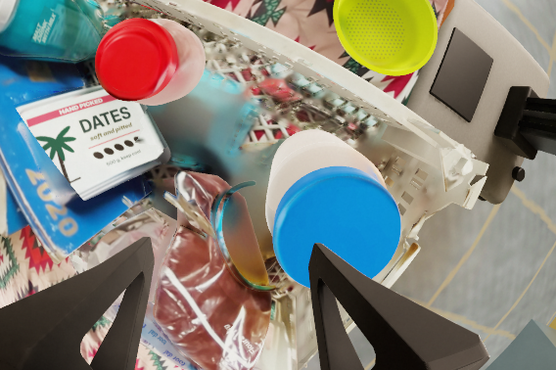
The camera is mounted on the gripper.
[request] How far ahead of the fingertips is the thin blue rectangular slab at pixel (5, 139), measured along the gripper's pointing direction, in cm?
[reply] 8.6
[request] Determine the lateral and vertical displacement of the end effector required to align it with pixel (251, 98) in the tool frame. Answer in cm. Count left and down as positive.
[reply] -1.5, -1.4
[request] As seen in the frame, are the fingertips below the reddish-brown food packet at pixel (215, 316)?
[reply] nope
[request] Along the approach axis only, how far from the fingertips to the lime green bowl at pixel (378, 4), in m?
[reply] 0.233
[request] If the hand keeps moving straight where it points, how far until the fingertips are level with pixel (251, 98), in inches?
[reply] 8.9
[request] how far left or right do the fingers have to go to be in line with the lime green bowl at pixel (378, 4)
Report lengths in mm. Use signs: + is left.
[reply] -160
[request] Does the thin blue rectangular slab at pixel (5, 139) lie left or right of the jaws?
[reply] left
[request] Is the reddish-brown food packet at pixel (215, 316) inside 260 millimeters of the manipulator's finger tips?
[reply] yep
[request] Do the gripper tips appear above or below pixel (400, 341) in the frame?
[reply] above
